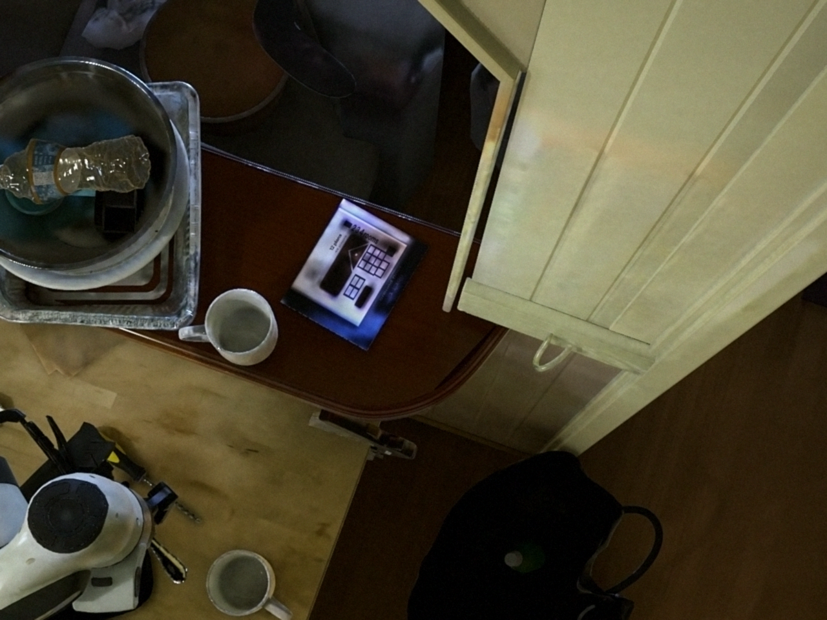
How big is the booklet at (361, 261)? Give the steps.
True size ≈ 16.2 cm
Edge pixels: (323, 326), (385, 222)
Size in the image = √((385 − 323)² + (326 − 222)²) = 121 px
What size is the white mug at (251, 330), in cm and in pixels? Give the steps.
True size ≈ 9.7 cm
Edge pixels: (207, 311), (276, 342)
Size in the image = √((276 − 207)² + (342 − 311)²) = 76 px
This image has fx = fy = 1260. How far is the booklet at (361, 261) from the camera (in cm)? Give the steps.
Depth = focal length × true size / size in the image = 1260 × 16.2 / 121 = 168.7 cm
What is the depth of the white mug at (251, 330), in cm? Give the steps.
Depth = focal length × true size / size in the image = 1260 × 9.7 / 76 = 160.8 cm
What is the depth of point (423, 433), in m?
2.690
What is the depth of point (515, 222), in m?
1.246
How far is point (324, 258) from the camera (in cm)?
165.2
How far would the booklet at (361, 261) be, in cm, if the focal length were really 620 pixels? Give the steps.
Depth = focal length × true size / size in the image = 620 × 16.2 / 121 = 83.0 cm
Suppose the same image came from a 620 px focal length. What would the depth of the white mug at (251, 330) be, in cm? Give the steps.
Depth = focal length × true size / size in the image = 620 × 9.7 / 76 = 79.1 cm
